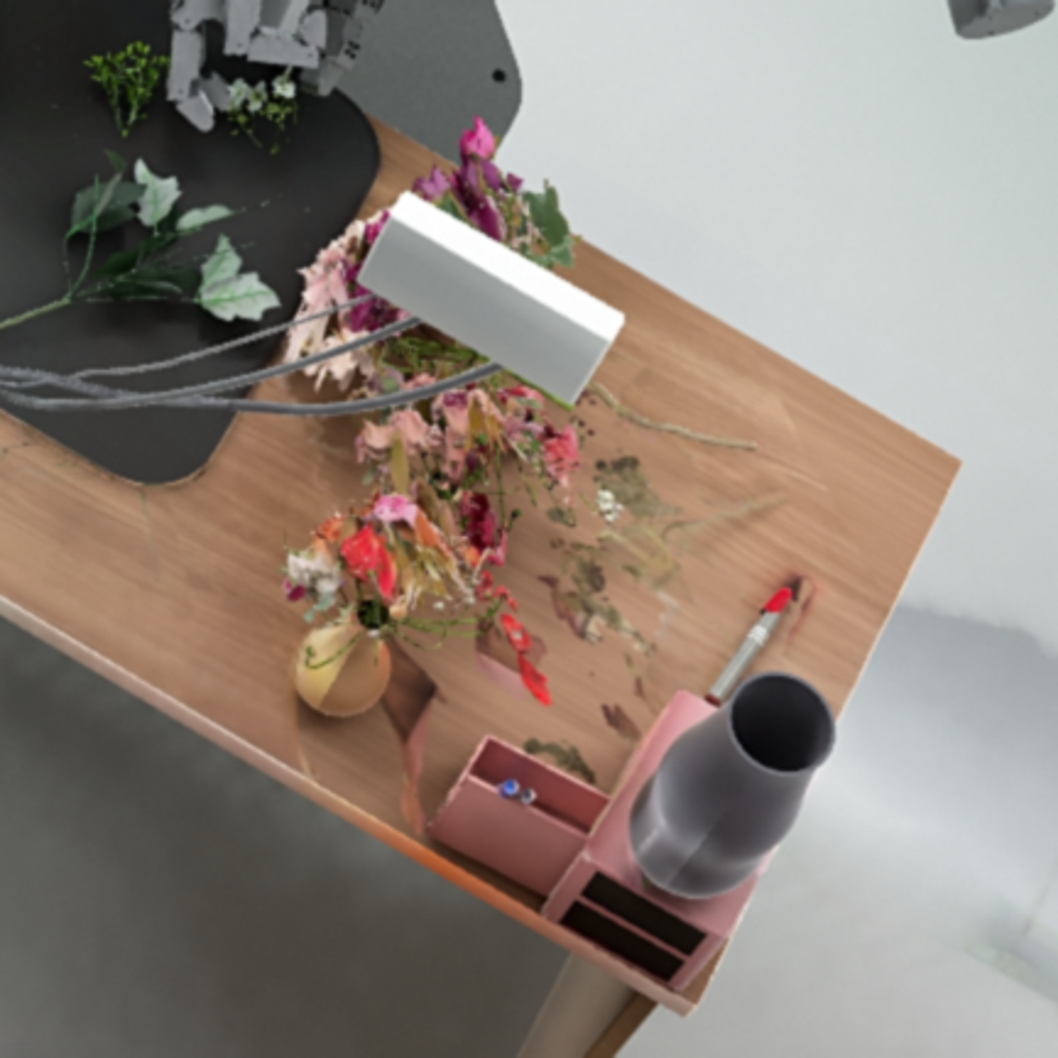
Measure how far the green leafy stem at [228, 300] and the dark vase at [716, 826] are from each other. Answer in m. Reply in plain English.
The distance separating the green leafy stem at [228, 300] and the dark vase at [716, 826] is roughly 0.57 m.

is the dark vase at [716, 826] over 0.06 m wide
Yes

